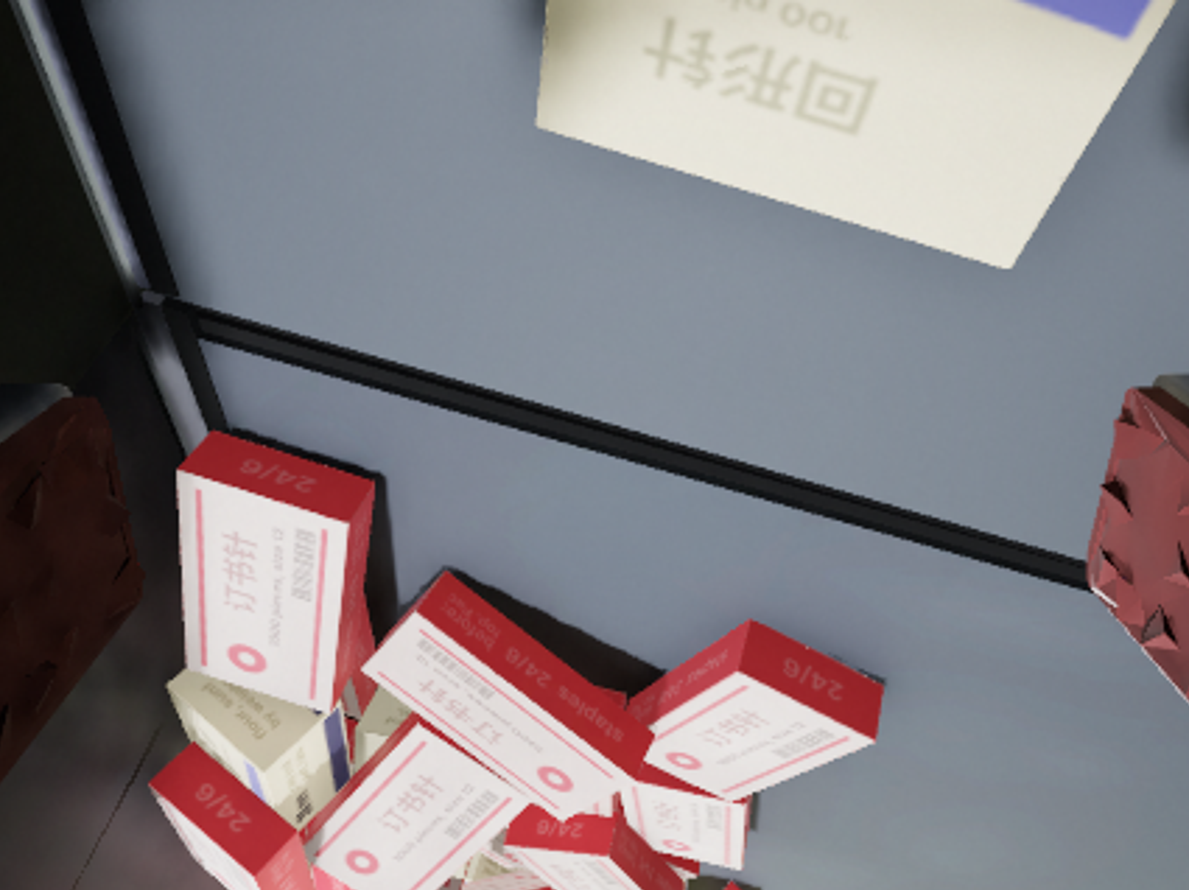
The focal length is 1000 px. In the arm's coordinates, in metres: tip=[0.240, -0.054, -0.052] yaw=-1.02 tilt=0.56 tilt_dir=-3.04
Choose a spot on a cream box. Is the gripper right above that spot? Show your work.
Cream box: pixel (306, 759)
Where the gripper would land: (729, 142)
Gap right in the picture ≈ -0.092 m
Gap up in the picture ≈ -0.195 m
Picture right, in the arm's axes = (cos(yaw), sin(yaw)) = (cos(-1.02), sin(-1.02)) = (0.523, -0.852)
Picture up, in the arm's axes = (-sin(yaw), cos(yaw)) = (0.852, 0.523)
Move = gap right × picture right + gap up × picture up = -0.092 × (0.523, -0.852) + (-0.195) × (0.852, 0.523) = (-0.214, -0.024) m
Goal = tip + move = (0.240, -0.054) + (-0.214, -0.024) = (0.026, -0.078) m
Distance to move = √((-0.214)² + (-0.024)²) = 0.215 m
Lined up (within 0.02 m)? 0.215 ≥ 0.02, so no
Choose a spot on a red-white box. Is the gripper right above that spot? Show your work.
Red-white box: pixel (390, 835)
Where the gripper would land: (729, 142)
Gap right in the picture ≈ -0.074 m
Gap up in the picture ≈ -0.231 m
Picture right, in the arm's axes = (cos(yaw), sin(yaw)) = (cos(-1.02), sin(-1.02)) = (0.523, -0.852)
Picture up, in the arm's axes = (-sin(yaw), cos(yaw)) = (0.852, 0.523)
Move = gap right × picture right + gap up × picture up = -0.074 × (0.523, -0.852) + (-0.231) × (0.852, 0.523) = (-0.236, -0.058) m
Goal = tip + move = (0.240, -0.054) + (-0.236, -0.058) = (0.004, -0.112) m
Distance to move = √((-0.236)² + (-0.058)²) = 0.243 m
Lined up (within 0.02 m)? 0.243 ≥ 0.02, so no
